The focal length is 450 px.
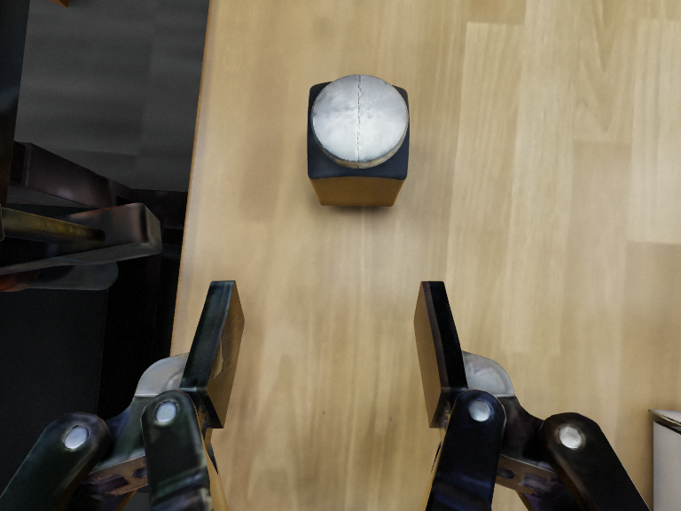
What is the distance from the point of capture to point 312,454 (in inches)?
7.96

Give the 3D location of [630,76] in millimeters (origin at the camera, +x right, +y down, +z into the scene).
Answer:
(137, -84, 210)

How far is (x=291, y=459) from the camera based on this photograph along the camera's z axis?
20.2 cm

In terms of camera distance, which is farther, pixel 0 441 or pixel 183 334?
pixel 0 441

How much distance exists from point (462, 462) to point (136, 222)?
0.157m

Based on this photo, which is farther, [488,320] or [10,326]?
[10,326]

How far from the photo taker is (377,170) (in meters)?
0.152

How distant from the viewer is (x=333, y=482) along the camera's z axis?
20.1 centimetres

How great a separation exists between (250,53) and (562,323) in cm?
19.3

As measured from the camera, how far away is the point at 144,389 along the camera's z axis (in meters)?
0.111

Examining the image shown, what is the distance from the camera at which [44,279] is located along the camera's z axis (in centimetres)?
25.4

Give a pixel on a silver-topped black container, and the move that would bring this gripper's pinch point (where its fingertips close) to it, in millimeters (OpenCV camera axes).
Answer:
(340, 144), offset (4, -47, -5)

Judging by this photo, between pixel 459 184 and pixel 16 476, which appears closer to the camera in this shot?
pixel 16 476

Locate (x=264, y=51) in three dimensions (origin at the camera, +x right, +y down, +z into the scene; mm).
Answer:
(-36, -97, 213)

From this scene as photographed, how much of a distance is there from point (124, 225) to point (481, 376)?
0.153 metres

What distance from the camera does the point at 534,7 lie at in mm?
213

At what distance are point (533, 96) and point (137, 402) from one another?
206 millimetres

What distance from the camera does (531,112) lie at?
210 millimetres
